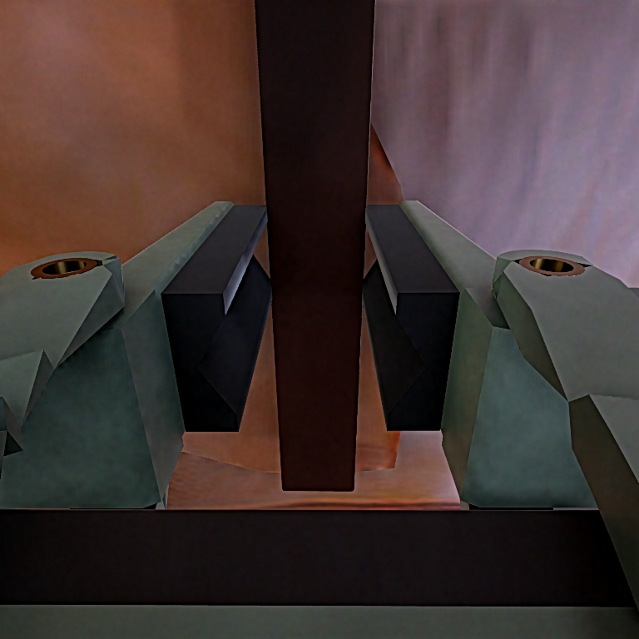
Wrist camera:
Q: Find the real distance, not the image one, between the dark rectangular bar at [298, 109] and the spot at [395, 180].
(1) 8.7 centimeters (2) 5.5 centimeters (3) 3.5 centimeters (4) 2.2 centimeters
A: 3
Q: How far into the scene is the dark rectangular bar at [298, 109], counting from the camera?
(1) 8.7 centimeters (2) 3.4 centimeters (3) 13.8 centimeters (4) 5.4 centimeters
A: 1
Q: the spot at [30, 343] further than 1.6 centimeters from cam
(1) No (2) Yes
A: 2
